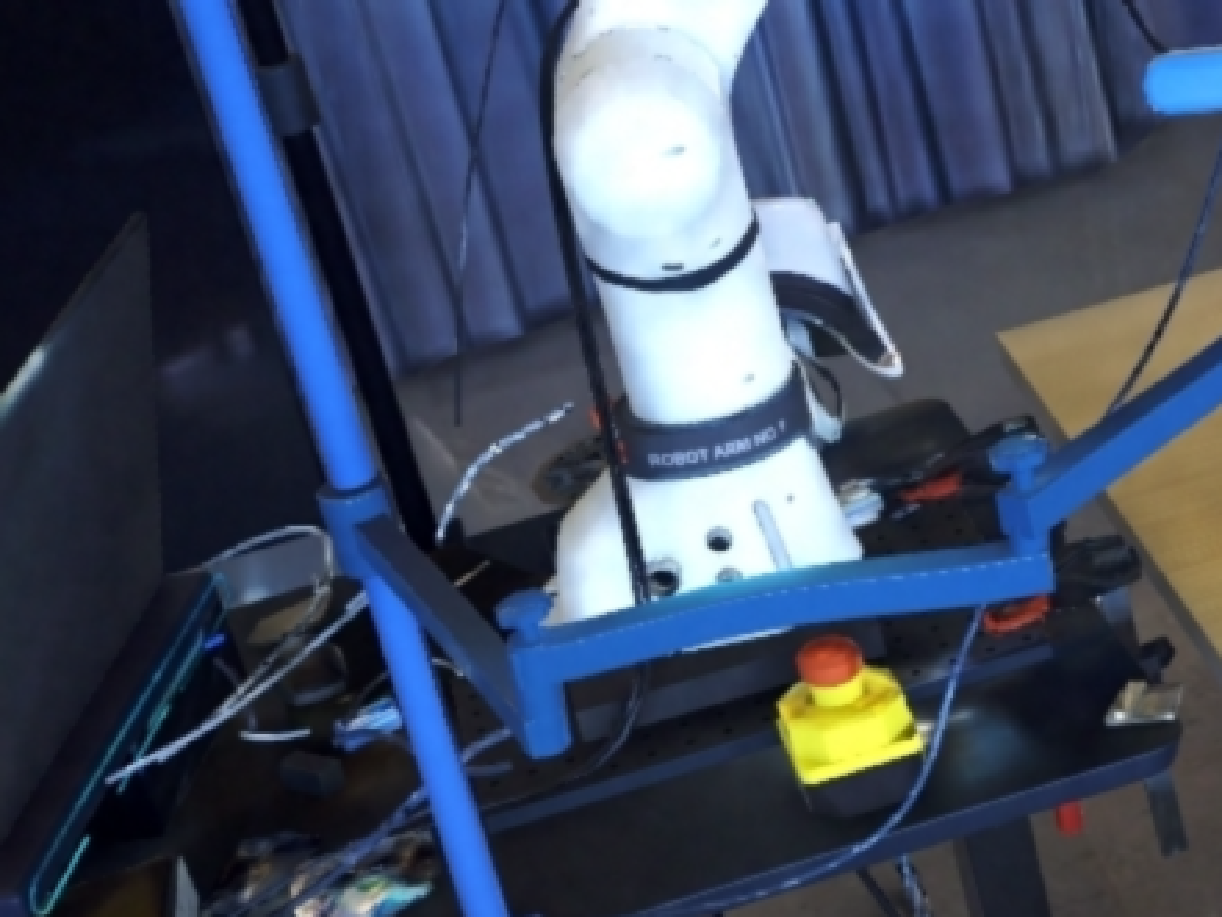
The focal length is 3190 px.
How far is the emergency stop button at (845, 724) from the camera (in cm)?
197.1
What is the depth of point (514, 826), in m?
2.033
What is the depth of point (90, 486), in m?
2.035
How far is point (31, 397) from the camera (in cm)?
189.0
